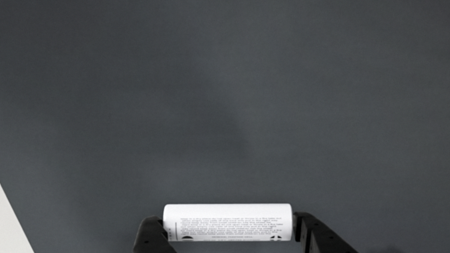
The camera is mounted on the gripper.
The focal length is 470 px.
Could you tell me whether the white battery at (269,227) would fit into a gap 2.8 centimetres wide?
yes

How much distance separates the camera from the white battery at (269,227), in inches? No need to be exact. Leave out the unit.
7

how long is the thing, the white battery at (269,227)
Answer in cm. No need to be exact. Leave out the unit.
5

